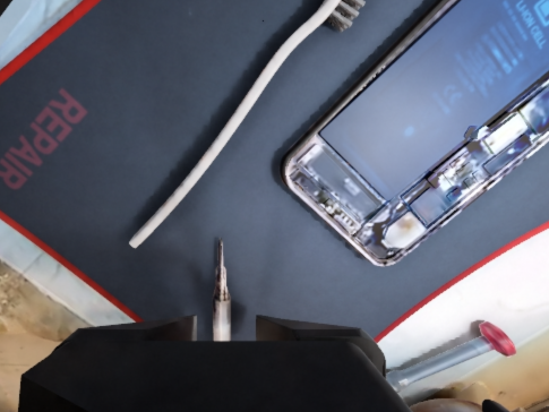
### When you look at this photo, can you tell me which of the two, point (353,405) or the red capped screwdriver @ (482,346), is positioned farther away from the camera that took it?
red capped screwdriver @ (482,346)

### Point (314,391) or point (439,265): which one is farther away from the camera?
point (439,265)

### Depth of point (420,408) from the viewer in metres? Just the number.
0.186

